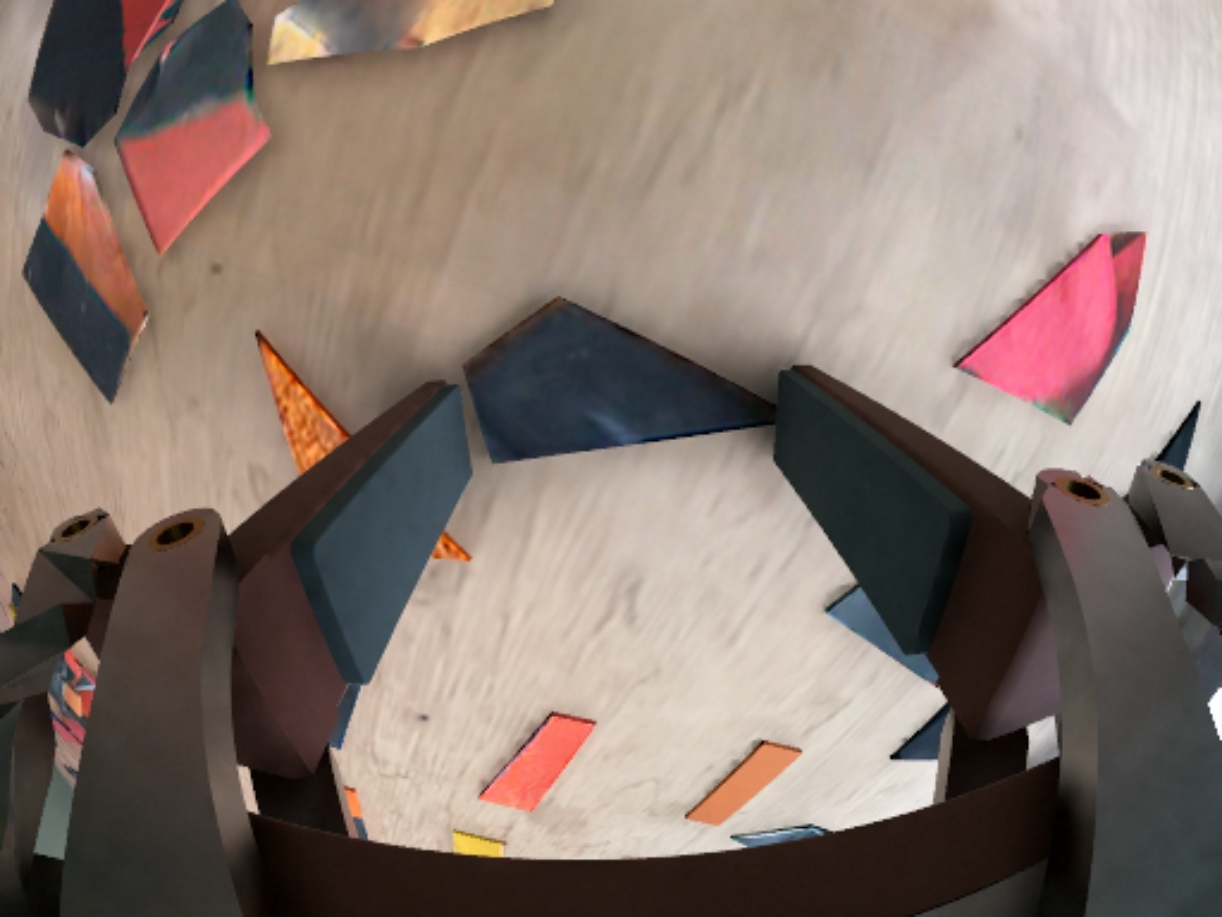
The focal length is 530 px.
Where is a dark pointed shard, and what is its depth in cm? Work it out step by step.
Position in the image: (514, 385)
Endpoints: (609, 320), (627, 446)
Span in the image = √((627 - 609)² + (446 - 320)²) = 127 px
Actual span ≈ 2.5 cm
Distance = focal length · actual span / span in the image = 530 · 2.5 / 127 = 10.4 cm
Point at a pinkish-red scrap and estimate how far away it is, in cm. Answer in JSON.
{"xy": [1060, 347], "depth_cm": 9.5}
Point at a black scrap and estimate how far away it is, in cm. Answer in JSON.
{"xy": [1180, 442], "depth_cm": 10.5}
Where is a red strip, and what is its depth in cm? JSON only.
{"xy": [545, 746], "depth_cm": 14.2}
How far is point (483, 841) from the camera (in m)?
0.170
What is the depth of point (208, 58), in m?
0.068
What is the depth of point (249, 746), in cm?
3.9
